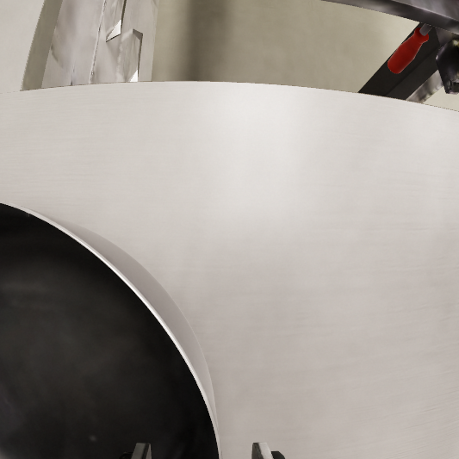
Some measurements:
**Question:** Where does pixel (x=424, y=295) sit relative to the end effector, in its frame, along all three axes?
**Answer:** Right by 18.0 centimeters; up by 6.6 centimeters; forward by 7.6 centimeters

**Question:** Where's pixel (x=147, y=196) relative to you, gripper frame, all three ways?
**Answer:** Left by 3.7 centimeters; up by 14.4 centimeters; forward by 7.8 centimeters

